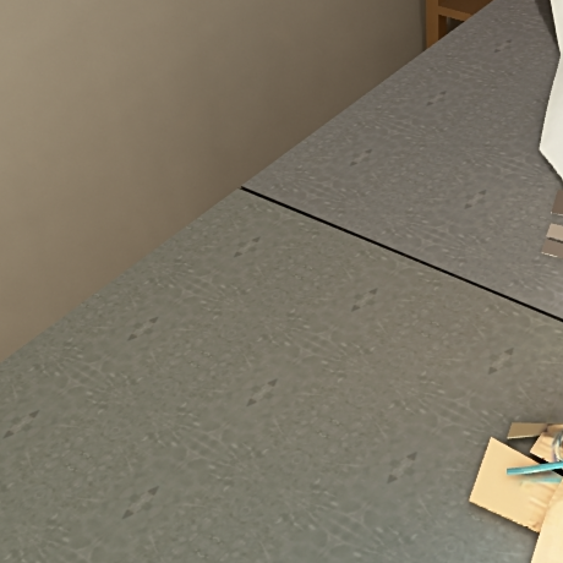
The spot at column 21, row 169 is at a depth of 2.20 m.
The spot at column 6, row 15 appears at a camera distance of 2.04 m.
As for the spot at column 80, row 127 and the spot at column 318, row 524, the farther away is the spot at column 80, row 127.
The picture puts the spot at column 64, row 42 at a depth of 2.17 m.
In this image, the depth of the spot at column 383, row 197 is roughly 1.42 m.
The camera is separated from the spot at column 86, row 104 by 2.27 m.
